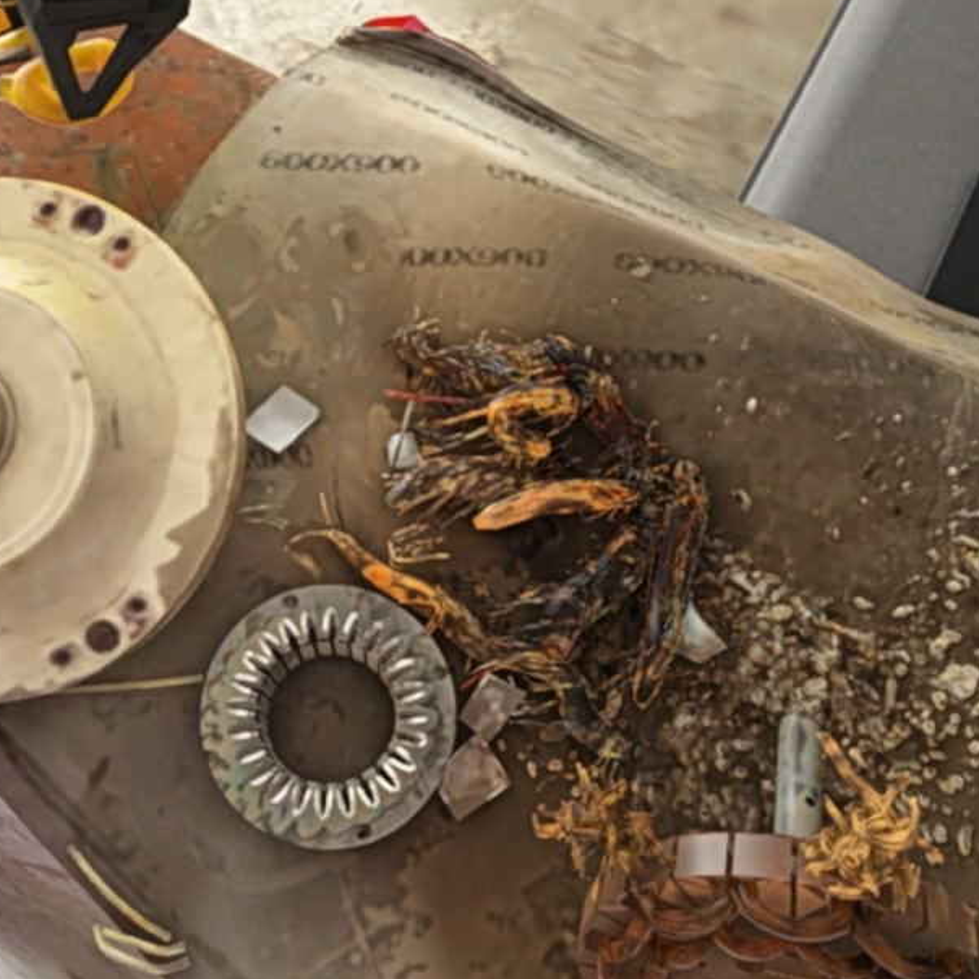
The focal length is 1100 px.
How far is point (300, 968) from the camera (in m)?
0.395
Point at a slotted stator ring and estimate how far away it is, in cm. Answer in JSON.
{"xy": [410, 790], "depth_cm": 38.7}
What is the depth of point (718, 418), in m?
0.457
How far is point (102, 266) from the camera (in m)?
0.421
